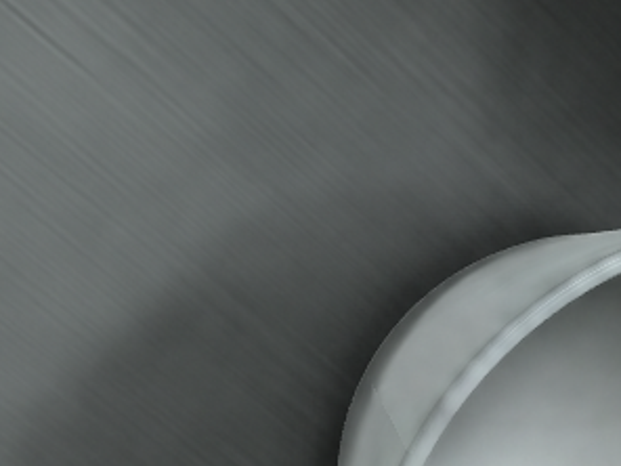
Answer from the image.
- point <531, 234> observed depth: 27.2 cm
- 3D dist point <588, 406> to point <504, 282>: 6.0 cm
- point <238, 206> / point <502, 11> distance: 6.6 cm
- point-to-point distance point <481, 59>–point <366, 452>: 8.5 cm
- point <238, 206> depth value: 25.5 cm
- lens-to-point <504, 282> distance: 22.7 cm
